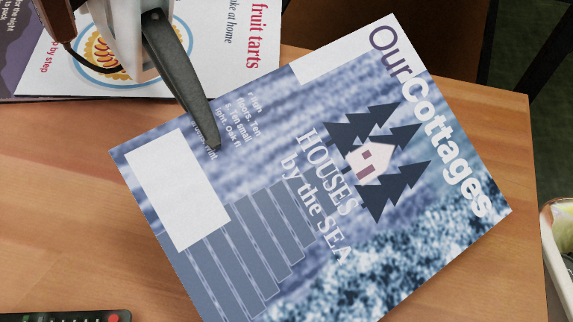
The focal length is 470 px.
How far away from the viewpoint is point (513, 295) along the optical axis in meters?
0.420

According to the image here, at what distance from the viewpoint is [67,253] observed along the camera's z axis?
41.9 centimetres

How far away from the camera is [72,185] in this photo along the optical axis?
457 mm

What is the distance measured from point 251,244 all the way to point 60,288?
0.182m

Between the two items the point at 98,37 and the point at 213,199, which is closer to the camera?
the point at 213,199

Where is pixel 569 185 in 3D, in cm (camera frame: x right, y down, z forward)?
(62.9, 5.4, 104.0)

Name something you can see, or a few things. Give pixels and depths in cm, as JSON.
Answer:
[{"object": "magazine", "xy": [352, 129], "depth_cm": 39.7}]

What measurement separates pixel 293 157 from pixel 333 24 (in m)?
0.766

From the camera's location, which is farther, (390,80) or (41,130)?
(41,130)

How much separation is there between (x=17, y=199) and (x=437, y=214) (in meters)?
0.389

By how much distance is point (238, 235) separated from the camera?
35.0cm

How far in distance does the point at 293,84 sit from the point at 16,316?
0.949ft

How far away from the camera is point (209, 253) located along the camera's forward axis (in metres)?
0.341

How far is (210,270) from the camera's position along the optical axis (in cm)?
33.9

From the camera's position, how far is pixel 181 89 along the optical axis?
1.150 feet

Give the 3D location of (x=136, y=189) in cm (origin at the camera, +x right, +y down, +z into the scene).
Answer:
(-10.8, 2.1, 33.7)

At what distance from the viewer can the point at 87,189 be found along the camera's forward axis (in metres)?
0.456

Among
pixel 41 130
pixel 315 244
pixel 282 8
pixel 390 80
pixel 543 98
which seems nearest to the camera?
pixel 315 244
